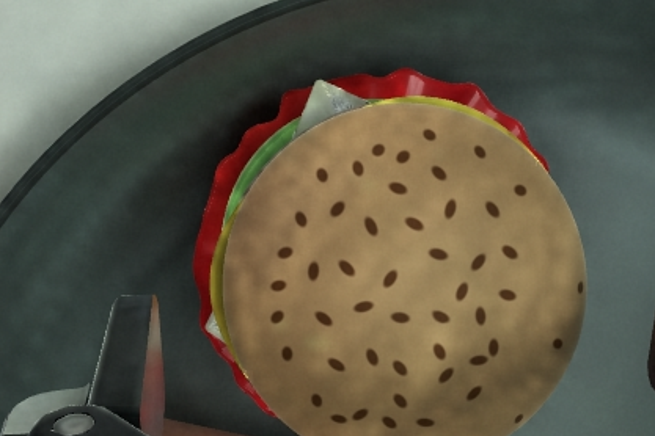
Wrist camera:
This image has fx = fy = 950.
**Question:** Does the spot at pixel (591, 323) lie on the left-hand or right-hand side of the gripper?
**Answer:** Right

**Question:** What's the image-vertical offset of the spot at pixel (333, 13) from the gripper's line in the wrist camera? I need it in centimetres.
**Answer:** 4.6 centimetres up

**Question:** In the gripper frame, what's the up/down move from the current aim to the spot at pixel (591, 323)? I need it in centimetres.
**Answer:** 2.8 centimetres down

**Question:** Tool tip moves 2 centimetres along its heading. Still short of the spot at pixel (591, 323) afterwards? Reply YES or NO.
**Answer:** YES

**Question:** The spot at pixel (333, 13) sideways from the fingers: how far? I need it in centimetres.
**Answer:** 0.9 centimetres left

